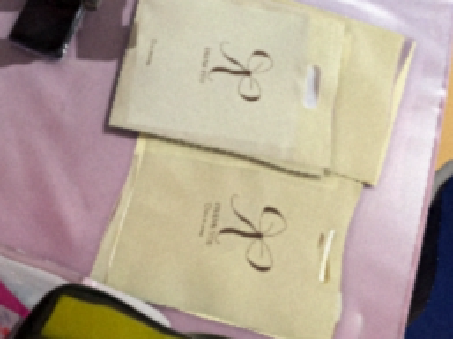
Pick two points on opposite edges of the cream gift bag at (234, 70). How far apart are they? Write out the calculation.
Physical span ≈ 30.9 cm
Edges: (128, 48), (336, 91)
Span in pixels = √((336 − 128)² + (91 − 48)²) = 212 px
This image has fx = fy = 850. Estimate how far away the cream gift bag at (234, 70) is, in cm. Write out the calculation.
Depth = focal length × physical span / span in pixels = 850 × 30.9 / 212 = 123.9 cm
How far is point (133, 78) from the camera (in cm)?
119.7
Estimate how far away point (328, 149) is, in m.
1.215
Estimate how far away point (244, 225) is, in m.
1.156
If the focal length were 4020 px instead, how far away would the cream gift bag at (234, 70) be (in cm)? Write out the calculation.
Depth = focal length × physical span / span in pixels = 4020 × 30.9 / 212 = 585.9 cm
